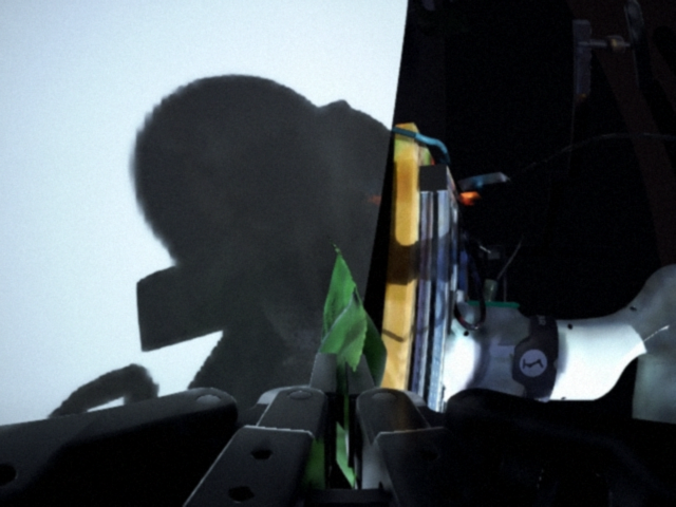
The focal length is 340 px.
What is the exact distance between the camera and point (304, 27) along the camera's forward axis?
196 millimetres

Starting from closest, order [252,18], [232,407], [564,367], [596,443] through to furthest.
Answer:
[596,443], [232,407], [252,18], [564,367]

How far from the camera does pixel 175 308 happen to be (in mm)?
122

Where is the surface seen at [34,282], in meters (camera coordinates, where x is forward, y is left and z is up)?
(0.072, 0.089, -0.009)

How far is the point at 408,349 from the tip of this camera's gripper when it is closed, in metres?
0.317

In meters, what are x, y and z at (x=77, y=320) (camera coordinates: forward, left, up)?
(0.085, 0.083, -0.021)

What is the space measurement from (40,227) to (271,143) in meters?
0.124

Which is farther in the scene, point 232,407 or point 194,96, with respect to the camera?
point 194,96

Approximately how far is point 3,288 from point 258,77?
0.494 ft

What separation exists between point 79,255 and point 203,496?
93 millimetres

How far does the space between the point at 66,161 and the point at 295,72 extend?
0.149 m

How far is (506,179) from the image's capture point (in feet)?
1.339

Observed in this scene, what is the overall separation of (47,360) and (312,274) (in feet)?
0.517

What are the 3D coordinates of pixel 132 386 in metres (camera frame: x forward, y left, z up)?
(0.102, 0.074, -0.048)

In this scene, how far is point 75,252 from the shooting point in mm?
85

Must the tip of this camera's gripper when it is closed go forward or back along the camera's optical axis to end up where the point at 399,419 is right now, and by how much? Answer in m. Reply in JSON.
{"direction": "back", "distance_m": 0.056}

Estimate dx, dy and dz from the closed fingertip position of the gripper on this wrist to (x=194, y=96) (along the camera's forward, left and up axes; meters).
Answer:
(0.013, 0.062, 0.110)

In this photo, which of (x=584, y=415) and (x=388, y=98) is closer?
(x=584, y=415)

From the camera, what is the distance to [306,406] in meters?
0.063

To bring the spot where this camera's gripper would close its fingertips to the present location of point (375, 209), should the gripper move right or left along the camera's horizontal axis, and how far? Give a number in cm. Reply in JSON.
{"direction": "right", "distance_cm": 3.3}

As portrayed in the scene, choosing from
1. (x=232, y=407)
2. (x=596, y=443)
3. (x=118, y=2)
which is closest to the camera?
(x=596, y=443)

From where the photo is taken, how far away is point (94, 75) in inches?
3.31

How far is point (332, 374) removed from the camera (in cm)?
8.9

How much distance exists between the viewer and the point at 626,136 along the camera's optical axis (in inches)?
9.36

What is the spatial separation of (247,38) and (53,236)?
134 millimetres

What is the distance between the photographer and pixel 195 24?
0.392 ft
